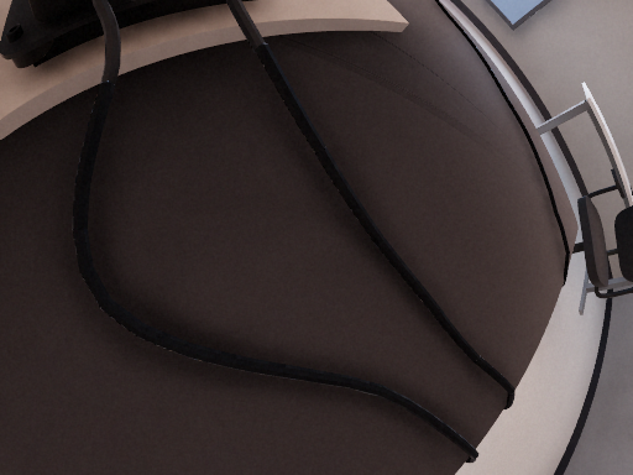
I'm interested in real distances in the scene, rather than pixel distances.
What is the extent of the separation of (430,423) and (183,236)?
4.41 inches

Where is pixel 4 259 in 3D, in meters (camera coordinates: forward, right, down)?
(0.050, -0.101, 0.007)

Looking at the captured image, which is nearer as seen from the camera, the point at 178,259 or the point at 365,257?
the point at 178,259

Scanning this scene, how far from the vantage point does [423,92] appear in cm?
14.0

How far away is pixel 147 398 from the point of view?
0.062 meters

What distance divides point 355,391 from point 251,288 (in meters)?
0.050

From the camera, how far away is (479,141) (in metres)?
0.151

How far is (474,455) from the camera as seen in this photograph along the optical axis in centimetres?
8.7

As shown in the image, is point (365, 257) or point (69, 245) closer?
point (69, 245)

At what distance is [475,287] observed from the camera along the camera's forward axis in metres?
0.119

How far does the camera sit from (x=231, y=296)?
79 mm

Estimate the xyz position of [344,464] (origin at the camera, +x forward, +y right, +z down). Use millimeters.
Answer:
(78, 10, 81)

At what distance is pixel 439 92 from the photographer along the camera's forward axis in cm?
14.7

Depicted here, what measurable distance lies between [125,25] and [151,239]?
0.090 m

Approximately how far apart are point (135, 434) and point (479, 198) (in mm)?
182

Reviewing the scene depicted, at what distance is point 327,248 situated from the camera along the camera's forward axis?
94 millimetres

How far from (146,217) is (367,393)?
9.3cm

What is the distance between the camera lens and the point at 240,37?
0.325 ft

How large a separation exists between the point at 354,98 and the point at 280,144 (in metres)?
0.047

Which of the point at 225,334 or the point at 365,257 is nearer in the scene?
the point at 225,334

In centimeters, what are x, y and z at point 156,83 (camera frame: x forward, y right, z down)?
(8.3, -6.0, -5.8)
